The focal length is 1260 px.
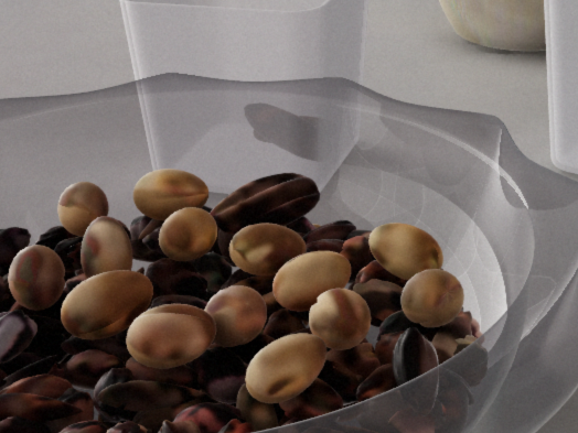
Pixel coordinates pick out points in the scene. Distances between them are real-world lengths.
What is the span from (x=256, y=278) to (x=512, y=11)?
23.4cm

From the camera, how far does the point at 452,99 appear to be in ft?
1.516

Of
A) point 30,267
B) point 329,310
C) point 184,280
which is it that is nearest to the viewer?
point 329,310

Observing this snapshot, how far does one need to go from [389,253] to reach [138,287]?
57 mm

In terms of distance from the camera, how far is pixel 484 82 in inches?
18.77

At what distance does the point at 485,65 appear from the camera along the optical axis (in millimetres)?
493

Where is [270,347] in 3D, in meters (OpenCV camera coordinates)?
(-0.004, 0.026, 0.248)

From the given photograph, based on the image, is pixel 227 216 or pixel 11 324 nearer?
pixel 11 324

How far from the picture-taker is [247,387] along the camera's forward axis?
24.8cm

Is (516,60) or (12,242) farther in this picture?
(516,60)

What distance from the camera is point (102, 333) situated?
27.0 cm

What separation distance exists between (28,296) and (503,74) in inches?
10.16

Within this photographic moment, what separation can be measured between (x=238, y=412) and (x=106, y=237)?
2.44 inches

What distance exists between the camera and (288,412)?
0.253 m

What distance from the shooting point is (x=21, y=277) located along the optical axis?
278 mm

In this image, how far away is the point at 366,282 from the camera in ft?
0.948

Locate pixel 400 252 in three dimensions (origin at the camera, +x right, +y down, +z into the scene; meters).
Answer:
(0.025, 0.008, 0.282)
